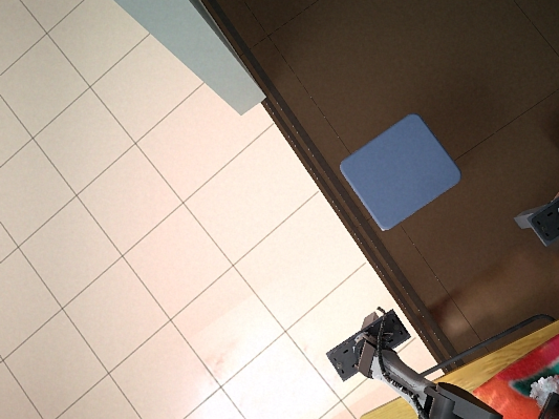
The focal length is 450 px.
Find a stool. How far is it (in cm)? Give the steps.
Pixel: (396, 155)
Endpoints: (360, 199), (440, 143)
Size in pixels = sqrt((440 - 360)**2 + (199 - 143)**2) = 98 px
Real size ~ 29.8 cm
Depth = focal length * real size / size in pixels = 450 * 29.8 / 98 = 136.8 cm
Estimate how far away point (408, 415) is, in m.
1.147
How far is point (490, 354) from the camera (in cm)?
113.7
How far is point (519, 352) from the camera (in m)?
1.130
